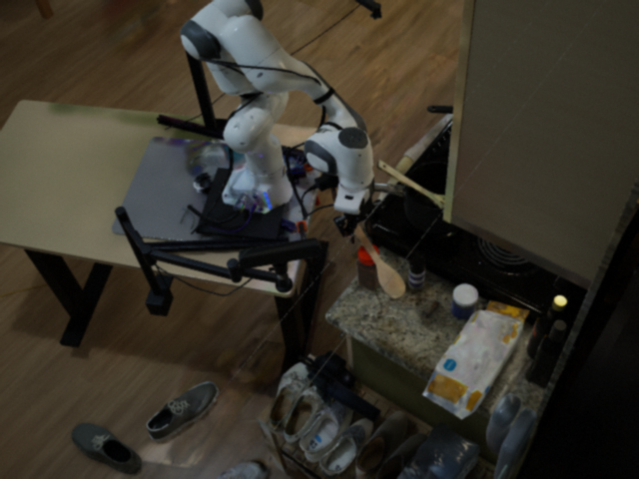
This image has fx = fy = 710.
Is the gap between the camera and the slotted wooden spoon located at [389, 172] smaller than 100 centimetres?
Answer:
No
Estimate the distance from the camera to the wooden cooking utensil located at [397, 284]. Answer in centimeters.
Answer:
The wooden cooking utensil located at [397, 284] sits about 183 centimetres away.
I'm trying to figure out if the grey shoe located at [183, 416] or the cabinet door located at [461, 76] is closer to the camera. Which?
Answer:
The cabinet door sits closer.
Which has the larger depth value, the point at [540, 157] or the point at [250, 37]?
Answer:
I'd go with the point at [250, 37].
distance camera the point at [96, 317]
Answer in centimeters.
Answer:
About 302 centimetres.
